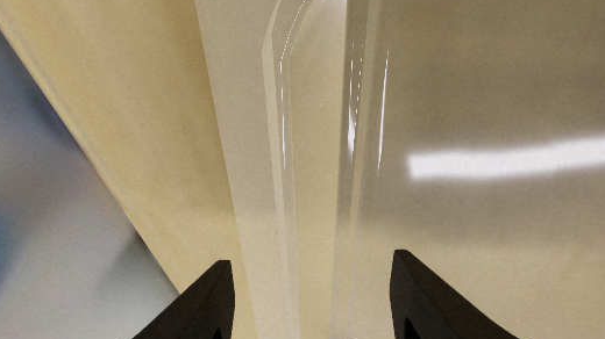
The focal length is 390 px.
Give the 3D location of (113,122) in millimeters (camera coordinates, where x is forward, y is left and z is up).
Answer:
(120, 58, 14)

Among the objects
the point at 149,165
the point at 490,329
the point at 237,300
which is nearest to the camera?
the point at 490,329

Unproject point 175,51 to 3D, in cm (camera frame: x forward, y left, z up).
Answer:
(9.8, 3.2, 3.0)

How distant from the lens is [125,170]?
0.134 meters

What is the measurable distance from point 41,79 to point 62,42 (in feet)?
0.060

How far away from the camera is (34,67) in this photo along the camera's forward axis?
0.373 feet

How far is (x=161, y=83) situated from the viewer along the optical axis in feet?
0.345

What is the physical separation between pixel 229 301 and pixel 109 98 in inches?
2.68

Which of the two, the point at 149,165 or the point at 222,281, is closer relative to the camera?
the point at 222,281

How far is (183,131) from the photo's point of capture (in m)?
0.115

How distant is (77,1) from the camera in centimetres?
9.6

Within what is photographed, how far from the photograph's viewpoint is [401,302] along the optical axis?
8.3 centimetres

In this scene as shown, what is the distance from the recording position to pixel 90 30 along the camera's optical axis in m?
0.100

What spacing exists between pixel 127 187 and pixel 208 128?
0.049m

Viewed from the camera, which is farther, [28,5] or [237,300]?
[237,300]

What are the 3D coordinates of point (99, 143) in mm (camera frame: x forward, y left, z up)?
(128, 66, 9)

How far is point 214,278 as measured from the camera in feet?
0.266

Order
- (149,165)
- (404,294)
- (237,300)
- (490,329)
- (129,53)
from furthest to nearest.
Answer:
(237,300) → (149,165) → (129,53) → (404,294) → (490,329)

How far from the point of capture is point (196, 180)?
0.418ft

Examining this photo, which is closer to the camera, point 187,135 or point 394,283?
point 394,283

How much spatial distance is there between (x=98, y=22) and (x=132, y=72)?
0.046ft

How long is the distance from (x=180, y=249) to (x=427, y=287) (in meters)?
0.113

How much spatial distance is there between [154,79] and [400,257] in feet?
0.255
